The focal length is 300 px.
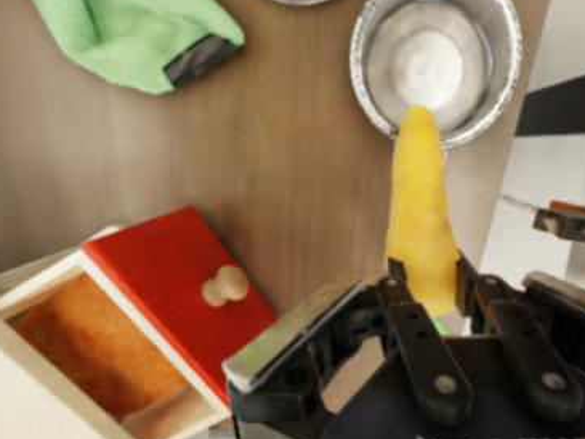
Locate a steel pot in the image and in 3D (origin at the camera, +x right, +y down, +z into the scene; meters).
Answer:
(414, 20), at (0.083, -0.130, 0.181)

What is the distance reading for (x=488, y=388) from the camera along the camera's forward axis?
2.44 inches

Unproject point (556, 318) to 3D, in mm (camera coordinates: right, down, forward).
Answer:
(107, 40, 92)

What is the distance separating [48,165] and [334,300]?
0.860 ft

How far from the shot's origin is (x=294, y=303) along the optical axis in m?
0.26

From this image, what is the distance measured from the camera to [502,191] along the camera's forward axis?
2.589ft

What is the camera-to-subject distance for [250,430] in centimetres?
7.8

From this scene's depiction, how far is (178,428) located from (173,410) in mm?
28

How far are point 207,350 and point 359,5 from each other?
228 millimetres

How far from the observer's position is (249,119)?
23.0cm

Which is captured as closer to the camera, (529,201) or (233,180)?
(233,180)

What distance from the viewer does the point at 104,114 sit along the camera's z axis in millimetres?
257

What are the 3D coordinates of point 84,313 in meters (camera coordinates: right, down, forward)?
(-0.109, 0.055, 0.211)

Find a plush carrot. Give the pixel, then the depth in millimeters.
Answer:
[417, 180], 128 millimeters

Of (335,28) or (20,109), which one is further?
(20,109)

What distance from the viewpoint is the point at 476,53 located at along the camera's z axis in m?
0.17

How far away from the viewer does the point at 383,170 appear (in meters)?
0.21

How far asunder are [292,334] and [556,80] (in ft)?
3.47

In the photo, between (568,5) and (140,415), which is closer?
(140,415)
